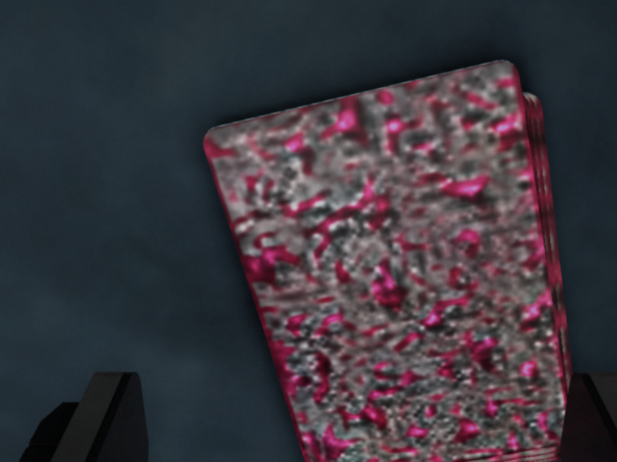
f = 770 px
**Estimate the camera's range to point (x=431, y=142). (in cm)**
14.0 cm

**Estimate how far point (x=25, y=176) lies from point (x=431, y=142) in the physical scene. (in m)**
0.079 m

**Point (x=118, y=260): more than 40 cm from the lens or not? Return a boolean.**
False

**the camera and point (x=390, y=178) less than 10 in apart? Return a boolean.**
True

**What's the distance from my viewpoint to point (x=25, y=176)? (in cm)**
15.2 cm

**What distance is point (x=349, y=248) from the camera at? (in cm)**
15.0 cm

